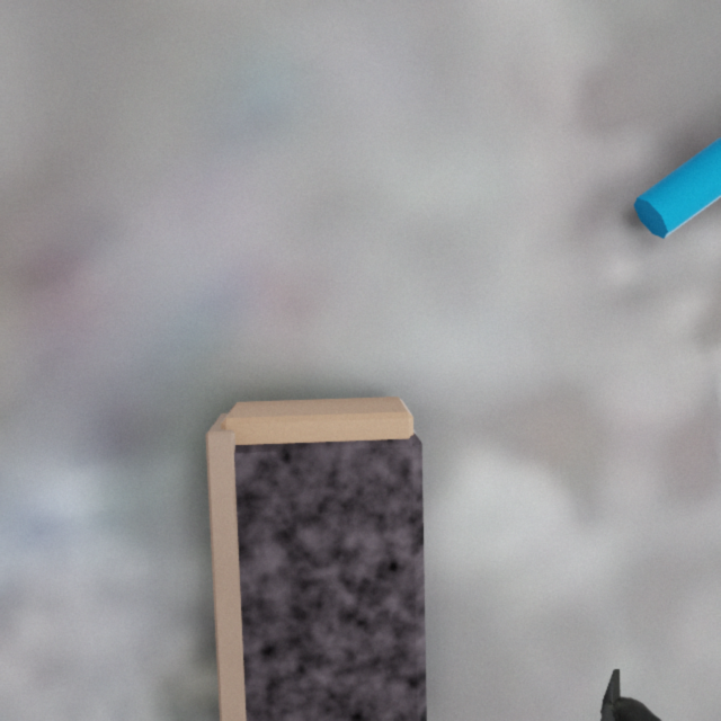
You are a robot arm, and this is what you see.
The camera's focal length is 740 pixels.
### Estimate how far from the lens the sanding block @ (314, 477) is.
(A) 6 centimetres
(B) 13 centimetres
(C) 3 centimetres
(B)

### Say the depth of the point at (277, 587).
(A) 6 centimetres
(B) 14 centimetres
(B)

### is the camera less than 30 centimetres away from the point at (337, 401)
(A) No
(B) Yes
(B)

